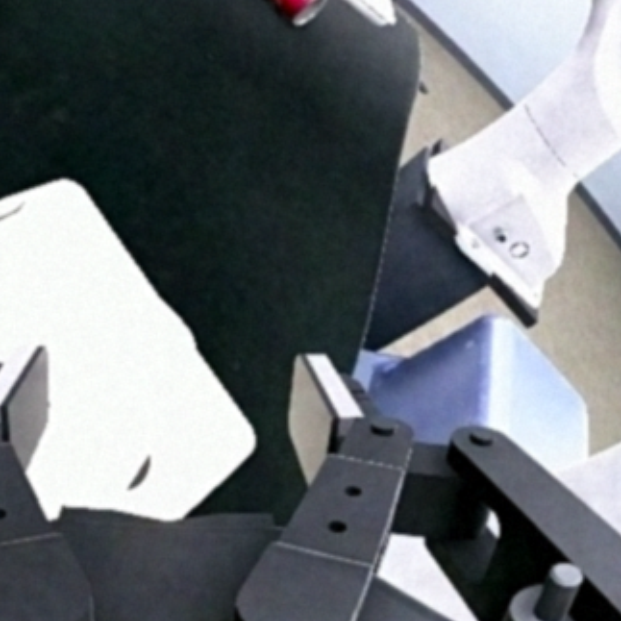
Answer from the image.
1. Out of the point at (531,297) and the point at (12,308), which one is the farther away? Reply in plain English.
The point at (531,297) is further.
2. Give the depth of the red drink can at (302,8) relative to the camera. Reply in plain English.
The camera is 660mm from the red drink can at (302,8).
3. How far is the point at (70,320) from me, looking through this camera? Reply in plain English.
Somewhere near 263mm.
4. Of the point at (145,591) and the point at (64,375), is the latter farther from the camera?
yes
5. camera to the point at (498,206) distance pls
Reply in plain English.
Depth: 650mm.
